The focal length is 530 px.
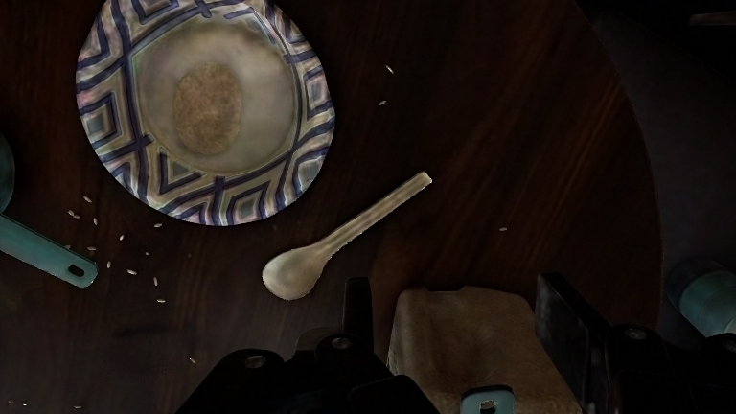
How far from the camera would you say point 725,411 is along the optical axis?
0.11m

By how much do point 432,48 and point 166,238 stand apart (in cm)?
22.8

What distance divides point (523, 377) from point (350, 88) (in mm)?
204

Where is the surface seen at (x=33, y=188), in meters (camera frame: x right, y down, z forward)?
(-0.233, -0.013, 0.372)

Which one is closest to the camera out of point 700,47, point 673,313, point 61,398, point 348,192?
point 348,192

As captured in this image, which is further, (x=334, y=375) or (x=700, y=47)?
(x=700, y=47)

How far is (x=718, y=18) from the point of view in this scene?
4.097 feet

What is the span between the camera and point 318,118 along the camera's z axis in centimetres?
31.4

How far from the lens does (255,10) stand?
292 millimetres

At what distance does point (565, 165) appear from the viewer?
0.36 metres

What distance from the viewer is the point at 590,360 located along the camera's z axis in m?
0.13

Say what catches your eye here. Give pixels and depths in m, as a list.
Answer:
- cream spoon (306, 267): 0.392 m
- teal measuring cup (41, 259): 0.335 m
- patterned white bowl (125, 59): 0.320 m

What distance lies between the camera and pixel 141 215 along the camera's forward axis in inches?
14.92

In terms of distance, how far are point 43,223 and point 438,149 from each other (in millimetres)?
285

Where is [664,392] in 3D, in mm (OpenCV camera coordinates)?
(51, 32, 92)

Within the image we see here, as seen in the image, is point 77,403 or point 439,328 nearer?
point 439,328

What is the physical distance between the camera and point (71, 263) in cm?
33.8

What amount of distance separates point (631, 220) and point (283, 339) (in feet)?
0.89
